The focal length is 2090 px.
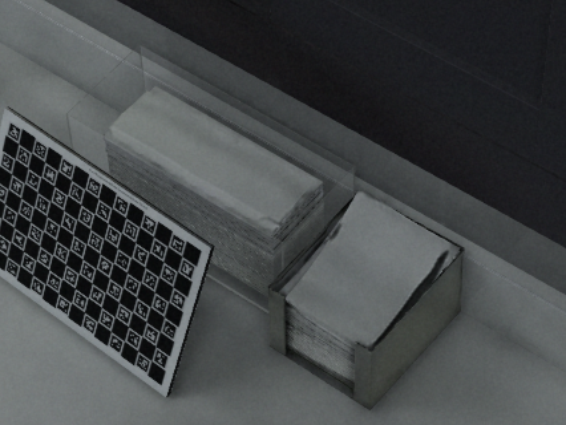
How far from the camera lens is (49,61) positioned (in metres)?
2.58

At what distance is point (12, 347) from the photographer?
7.671ft

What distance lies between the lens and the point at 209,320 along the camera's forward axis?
92.66 inches

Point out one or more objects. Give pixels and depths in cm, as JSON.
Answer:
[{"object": "checkerboard calibration board", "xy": [118, 287], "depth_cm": 228.2}]

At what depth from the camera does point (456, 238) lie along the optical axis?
2288 mm

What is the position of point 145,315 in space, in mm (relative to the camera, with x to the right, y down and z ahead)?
(-150, 112, 2270)

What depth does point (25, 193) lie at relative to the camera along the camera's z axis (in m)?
2.33

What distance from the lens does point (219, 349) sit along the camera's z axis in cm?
232.9

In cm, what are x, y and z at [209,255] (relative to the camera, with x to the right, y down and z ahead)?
(-7.7, 4.5, 218.8)

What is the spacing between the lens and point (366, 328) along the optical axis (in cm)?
223.1

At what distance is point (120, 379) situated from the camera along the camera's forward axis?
230.8 cm
